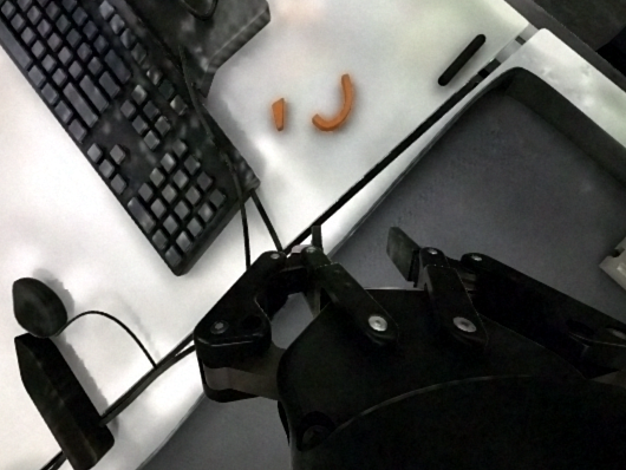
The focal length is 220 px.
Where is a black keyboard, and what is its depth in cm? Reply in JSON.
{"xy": [164, 163], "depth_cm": 22.1}
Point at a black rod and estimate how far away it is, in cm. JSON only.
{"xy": [450, 73], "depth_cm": 24.1}
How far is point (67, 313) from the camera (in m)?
0.240
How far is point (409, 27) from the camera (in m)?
0.261
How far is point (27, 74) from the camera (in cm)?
24.9
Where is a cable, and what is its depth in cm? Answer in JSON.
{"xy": [194, 99], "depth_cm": 21.3}
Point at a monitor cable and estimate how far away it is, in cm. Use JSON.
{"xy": [183, 5], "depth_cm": 24.5}
